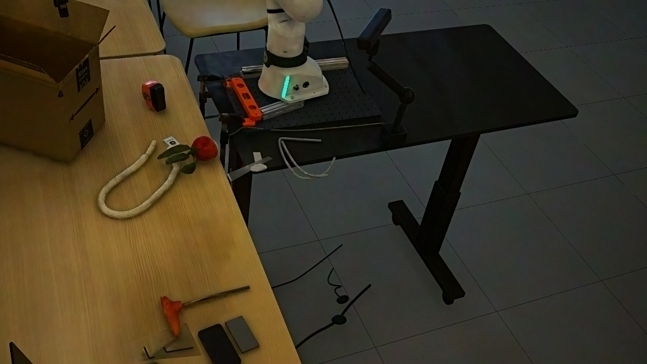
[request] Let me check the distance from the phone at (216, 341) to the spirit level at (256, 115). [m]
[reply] about 0.76 m
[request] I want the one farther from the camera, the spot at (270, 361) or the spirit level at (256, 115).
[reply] the spirit level at (256, 115)
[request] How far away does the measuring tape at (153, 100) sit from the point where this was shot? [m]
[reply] about 2.08 m
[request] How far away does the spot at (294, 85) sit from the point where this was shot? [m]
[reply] about 2.12 m
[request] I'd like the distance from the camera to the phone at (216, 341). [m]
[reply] about 1.54 m
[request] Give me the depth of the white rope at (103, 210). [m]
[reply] about 1.78 m
